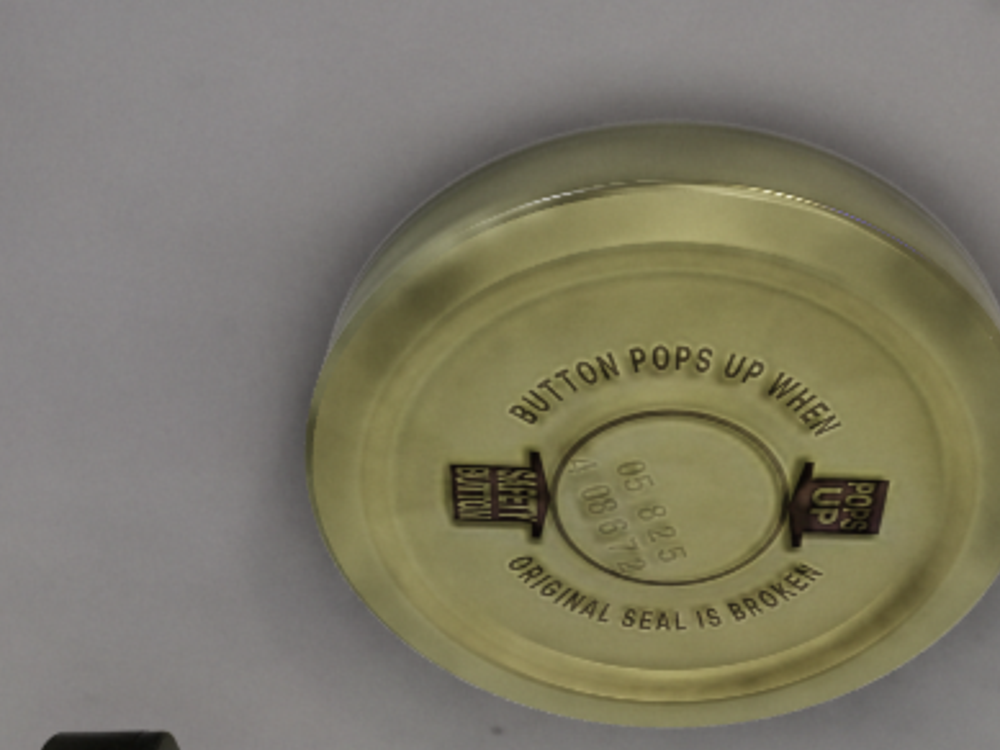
The gold lid sits 3.0 cm from the gripper's fingertips.
For the fingers to line up with the spot at pixel (132, 643), the hand should shift 6.9 cm left.
The left/right displacement of the spot at pixel (42, 319) relative to the tool tip is 6.5 cm left.
From the viewpoint of this photo, the spot at pixel (132, 643) is 14.6 cm away.
Along the tool axis, the spot at pixel (42, 319) sits beyond the tool tip by 3.6 cm.
